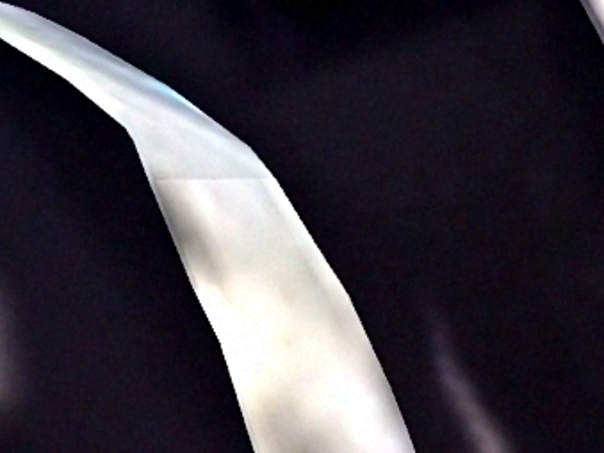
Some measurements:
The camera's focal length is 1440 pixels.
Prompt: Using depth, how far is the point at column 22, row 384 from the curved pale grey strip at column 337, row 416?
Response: 46 mm.

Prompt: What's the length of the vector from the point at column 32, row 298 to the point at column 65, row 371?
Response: 7 mm.

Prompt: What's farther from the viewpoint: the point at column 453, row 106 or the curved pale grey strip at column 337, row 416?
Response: The point at column 453, row 106.

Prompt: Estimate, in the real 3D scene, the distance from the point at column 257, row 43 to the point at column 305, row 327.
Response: 53 mm.

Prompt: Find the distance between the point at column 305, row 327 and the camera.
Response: 96 mm.

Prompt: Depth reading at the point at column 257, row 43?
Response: 143 mm.

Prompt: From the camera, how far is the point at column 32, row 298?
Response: 131 mm.

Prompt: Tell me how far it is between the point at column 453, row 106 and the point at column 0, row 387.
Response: 52 mm.

